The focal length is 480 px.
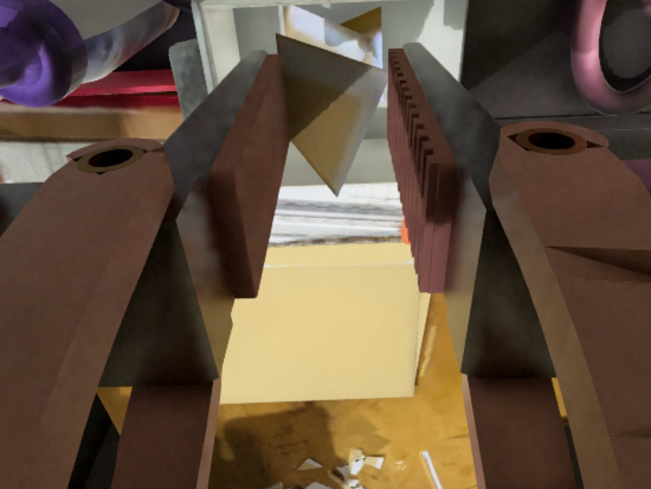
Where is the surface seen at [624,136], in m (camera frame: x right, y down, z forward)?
(0.072, -0.026, 0.115)

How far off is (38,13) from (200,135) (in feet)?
0.391

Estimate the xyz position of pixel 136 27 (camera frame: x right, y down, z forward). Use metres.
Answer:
(-0.075, -0.087, 0.192)

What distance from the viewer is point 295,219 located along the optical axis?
1.031 ft

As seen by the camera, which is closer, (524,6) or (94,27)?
(524,6)

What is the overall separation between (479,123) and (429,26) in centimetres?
8.7

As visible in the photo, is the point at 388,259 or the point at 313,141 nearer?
the point at 313,141

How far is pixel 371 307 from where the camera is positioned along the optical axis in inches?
13.91

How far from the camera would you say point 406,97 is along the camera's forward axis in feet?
0.243

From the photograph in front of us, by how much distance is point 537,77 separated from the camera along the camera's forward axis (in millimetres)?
107

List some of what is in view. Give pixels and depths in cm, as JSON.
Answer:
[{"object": "yellow card", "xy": [336, 251], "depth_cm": 32.1}]

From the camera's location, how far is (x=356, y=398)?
0.415 meters

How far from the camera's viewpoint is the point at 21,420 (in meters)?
0.021

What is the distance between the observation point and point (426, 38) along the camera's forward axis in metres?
0.136

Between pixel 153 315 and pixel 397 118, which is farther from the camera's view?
pixel 397 118

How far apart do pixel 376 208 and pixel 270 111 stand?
230mm

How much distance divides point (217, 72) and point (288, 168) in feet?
0.113

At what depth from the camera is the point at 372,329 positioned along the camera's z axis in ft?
1.204
